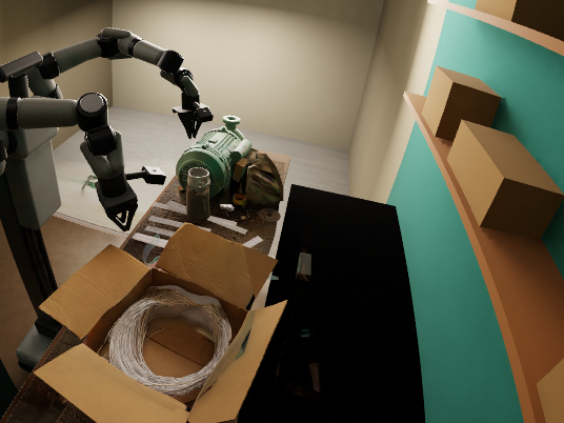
The vector from the big cardboard box seen at x=97, y=285 to the surface at x=561, y=383 has a length of 0.97m.
The picture puts the surface at x=55, y=129 at a depth of 1.00m.
In the depth comparison of the surface at x=445, y=148 and the camouflage bag seen at x=260, y=183, the closer one is the surface at x=445, y=148.
In this image, the depth of the big cardboard box seen at x=97, y=285 is roughly 0.87m.
